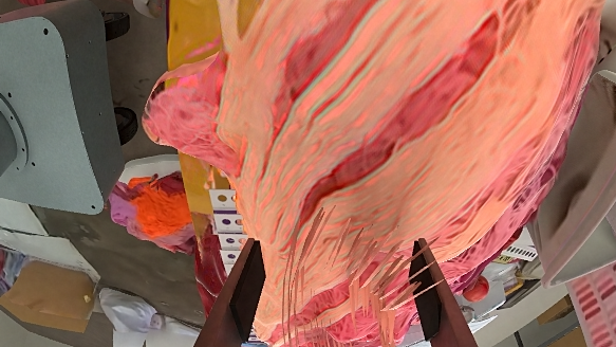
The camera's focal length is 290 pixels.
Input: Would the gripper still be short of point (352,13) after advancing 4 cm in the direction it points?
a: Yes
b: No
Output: b
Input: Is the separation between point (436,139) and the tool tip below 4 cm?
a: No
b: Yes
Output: a
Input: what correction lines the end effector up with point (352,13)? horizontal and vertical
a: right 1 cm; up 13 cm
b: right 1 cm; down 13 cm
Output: a
